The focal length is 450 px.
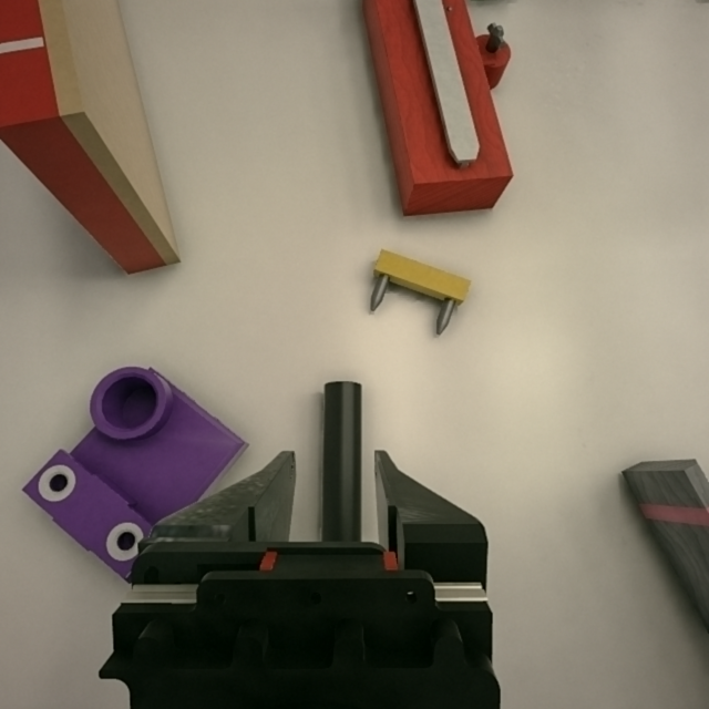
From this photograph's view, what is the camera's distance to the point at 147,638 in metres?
0.088

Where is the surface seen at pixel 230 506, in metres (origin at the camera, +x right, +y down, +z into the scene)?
(-0.035, 0.043, 0.127)

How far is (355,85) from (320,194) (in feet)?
0.289

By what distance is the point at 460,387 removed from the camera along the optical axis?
250 mm

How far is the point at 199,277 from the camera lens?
256 millimetres

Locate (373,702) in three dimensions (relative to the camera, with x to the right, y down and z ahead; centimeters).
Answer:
(0.4, 6.9, 8.8)

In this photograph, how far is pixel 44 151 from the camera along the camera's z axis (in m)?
0.161

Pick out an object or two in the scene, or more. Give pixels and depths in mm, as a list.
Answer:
- staple (396,264): 252 mm
- purple block (145,454): 211 mm
- black cylinder (338,449): 216 mm
- long light bar (437,54): 260 mm

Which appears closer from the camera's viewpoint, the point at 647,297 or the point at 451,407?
the point at 451,407

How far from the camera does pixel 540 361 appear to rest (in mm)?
257

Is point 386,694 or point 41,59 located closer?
point 386,694

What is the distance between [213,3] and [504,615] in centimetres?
42.0

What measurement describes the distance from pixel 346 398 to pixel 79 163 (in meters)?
0.148

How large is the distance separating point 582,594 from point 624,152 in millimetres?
278

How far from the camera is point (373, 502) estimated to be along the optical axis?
9.05 inches

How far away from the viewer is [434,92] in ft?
0.862

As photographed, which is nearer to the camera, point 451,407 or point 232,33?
point 451,407

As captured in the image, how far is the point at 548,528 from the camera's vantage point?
0.764 feet
